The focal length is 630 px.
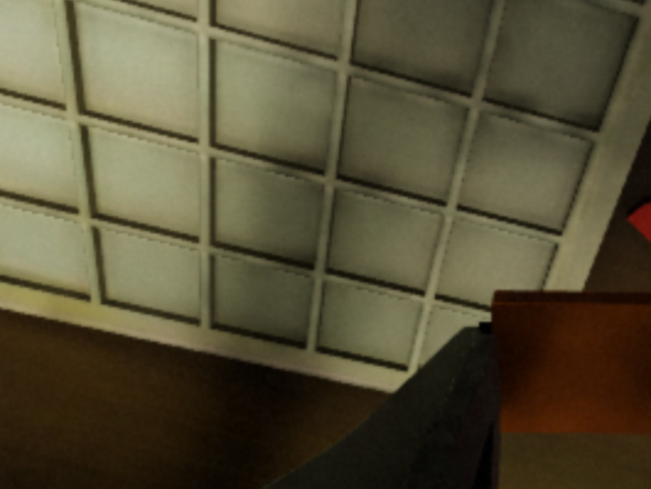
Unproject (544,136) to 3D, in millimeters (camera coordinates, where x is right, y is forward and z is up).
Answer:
(49, 134, 25)

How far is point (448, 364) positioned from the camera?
0.244ft

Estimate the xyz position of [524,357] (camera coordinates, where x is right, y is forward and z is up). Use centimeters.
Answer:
(2.8, 8.6, -1.6)

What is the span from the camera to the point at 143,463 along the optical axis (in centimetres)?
25.7

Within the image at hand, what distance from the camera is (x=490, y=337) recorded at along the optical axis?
83 millimetres

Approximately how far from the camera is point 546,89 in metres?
0.128

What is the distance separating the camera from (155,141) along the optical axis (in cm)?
16.8

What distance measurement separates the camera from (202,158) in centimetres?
16.6

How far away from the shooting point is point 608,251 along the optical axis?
0.148 meters

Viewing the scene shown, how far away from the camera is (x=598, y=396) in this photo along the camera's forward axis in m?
0.086

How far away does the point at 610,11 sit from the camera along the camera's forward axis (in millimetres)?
114
